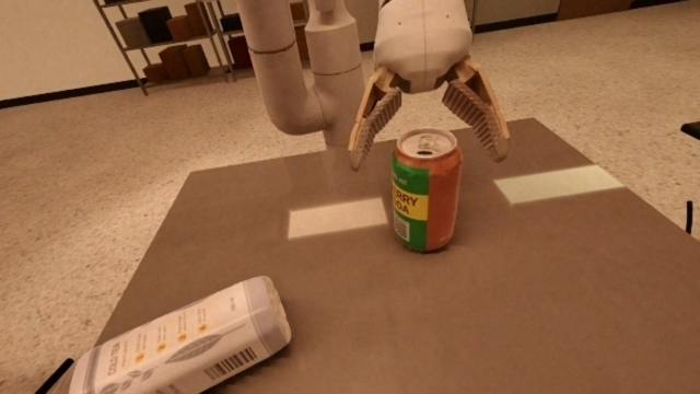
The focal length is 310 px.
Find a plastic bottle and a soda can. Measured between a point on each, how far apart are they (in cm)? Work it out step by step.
Plastic bottle: at (198, 357), depth: about 22.9 cm
Soda can: at (427, 174), depth: about 27.3 cm
Gap across the image: about 22.6 cm
Depth gap = 27.3 - 22.9 = 4.4 cm
Total distance = sqrt(gap across the image^2 + depth gap^2) = sqrt(22.6^2 + 4.4^2) = 23.0 cm
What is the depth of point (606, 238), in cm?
32.8
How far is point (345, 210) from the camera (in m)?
0.41
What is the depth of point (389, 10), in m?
0.29
